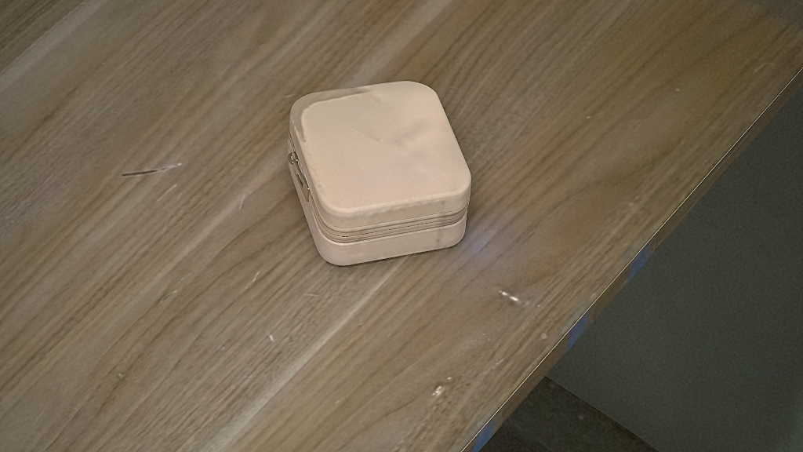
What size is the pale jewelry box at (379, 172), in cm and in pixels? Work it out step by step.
Real span ≈ 11.1 cm
Edge pixels: (364, 85), (394, 256)
Span in the image = √((394 − 364)² + (256 − 85)²) = 174 px
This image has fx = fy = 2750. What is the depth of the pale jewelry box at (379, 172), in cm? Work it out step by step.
Distance from the camera = focal length × real span / span in the image = 2750 × 11.1 / 174 = 175.4 cm
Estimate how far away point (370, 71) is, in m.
1.787
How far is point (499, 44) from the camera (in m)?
1.810
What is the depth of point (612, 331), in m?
2.570
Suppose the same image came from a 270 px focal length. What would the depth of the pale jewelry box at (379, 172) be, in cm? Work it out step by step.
Distance from the camera = focal length × real span / span in the image = 270 × 11.1 / 174 = 17.2 cm
